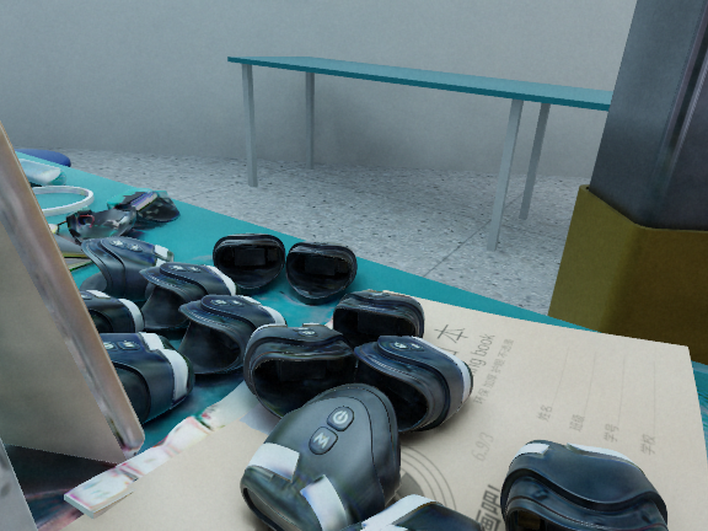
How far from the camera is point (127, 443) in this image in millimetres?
213

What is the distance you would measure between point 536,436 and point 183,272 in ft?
0.765

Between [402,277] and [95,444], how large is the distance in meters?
0.257

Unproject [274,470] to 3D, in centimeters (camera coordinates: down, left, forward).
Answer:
(7.4, 2.8, 17.8)

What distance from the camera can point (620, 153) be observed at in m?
0.523

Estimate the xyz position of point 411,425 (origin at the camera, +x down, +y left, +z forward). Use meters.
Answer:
(0.075, -0.027, 0.226)

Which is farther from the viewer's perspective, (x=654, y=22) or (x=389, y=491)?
(x=654, y=22)

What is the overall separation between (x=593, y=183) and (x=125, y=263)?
51.9cm

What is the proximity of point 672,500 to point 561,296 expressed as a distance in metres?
0.480

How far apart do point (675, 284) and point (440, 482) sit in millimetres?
428

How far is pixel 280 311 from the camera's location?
35.6 centimetres

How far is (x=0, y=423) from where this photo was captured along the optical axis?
0.721ft

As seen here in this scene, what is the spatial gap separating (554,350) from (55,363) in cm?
25.4

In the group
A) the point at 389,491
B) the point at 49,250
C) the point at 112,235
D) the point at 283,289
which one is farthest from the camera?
the point at 112,235

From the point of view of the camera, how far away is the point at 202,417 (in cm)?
24.2

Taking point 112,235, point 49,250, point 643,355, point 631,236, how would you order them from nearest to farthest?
point 49,250 → point 643,355 → point 112,235 → point 631,236

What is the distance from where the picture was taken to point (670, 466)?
0.664 ft

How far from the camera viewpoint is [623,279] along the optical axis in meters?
0.500

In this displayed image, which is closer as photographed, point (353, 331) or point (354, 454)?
point (354, 454)

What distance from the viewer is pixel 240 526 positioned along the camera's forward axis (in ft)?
0.611

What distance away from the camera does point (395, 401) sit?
0.816 feet

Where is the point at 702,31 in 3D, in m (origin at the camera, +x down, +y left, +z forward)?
(-0.205, -0.305, 0.404)

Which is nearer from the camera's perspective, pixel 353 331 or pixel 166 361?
pixel 166 361
